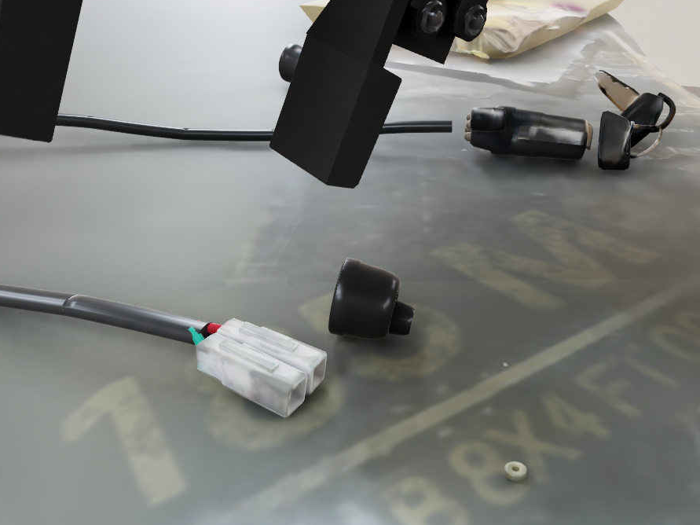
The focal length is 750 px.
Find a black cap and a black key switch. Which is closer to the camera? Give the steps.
Black cap: pixel (353, 306), depth ~ 17.9 cm
Black key switch: pixel (540, 133), depth ~ 30.7 cm
Comparison: 17.9 < 30.7
Answer: black cap
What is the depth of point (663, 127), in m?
0.333
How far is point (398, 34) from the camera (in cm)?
11.6
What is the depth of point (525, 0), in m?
0.583
